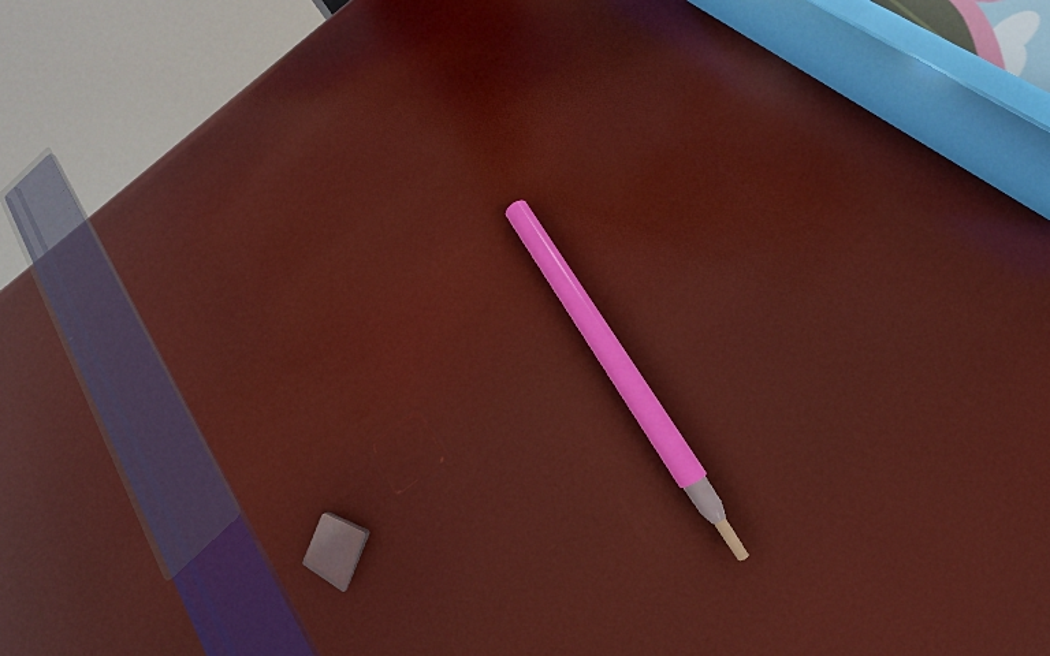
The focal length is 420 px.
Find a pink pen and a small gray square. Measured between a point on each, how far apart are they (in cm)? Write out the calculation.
Pink pen: pixel (596, 338), depth ~ 11.0 cm
Small gray square: pixel (346, 548), depth ~ 11.8 cm
Gap across the image ~ 9.2 cm
Depth gap = 11.8 - 11.0 = 0.8 cm
Total distance = sqrt(gap across the image**2 + depth gap**2) = sqrt(9.2**2 + 0.8**2) = 9.2 cm
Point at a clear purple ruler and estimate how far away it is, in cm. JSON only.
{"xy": [181, 488], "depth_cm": 13.2}
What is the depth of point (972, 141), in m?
0.100
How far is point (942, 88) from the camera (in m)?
0.097
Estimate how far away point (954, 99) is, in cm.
9.7
